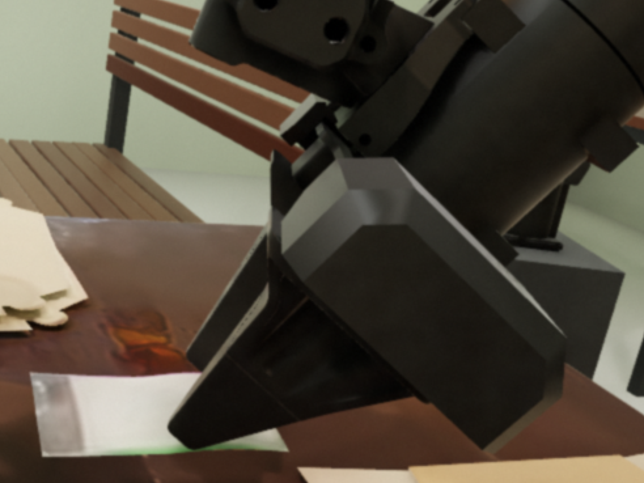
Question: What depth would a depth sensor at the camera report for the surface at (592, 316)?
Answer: Around 77.4 cm.

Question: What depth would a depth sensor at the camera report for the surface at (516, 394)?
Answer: Around 17.5 cm.

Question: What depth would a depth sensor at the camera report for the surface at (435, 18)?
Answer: Around 23.3 cm.

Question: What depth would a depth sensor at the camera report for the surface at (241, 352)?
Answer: Around 22.9 cm.

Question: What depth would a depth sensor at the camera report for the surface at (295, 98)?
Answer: Around 129.2 cm.

